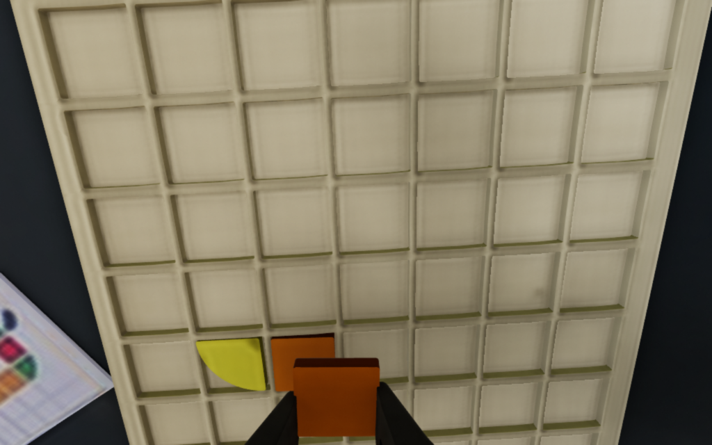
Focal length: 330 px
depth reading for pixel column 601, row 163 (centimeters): 11.6
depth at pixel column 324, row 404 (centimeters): 9.7
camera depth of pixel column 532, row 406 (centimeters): 14.7
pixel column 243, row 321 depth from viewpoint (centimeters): 13.2
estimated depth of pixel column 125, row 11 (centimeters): 10.2
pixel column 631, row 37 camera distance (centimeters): 10.9
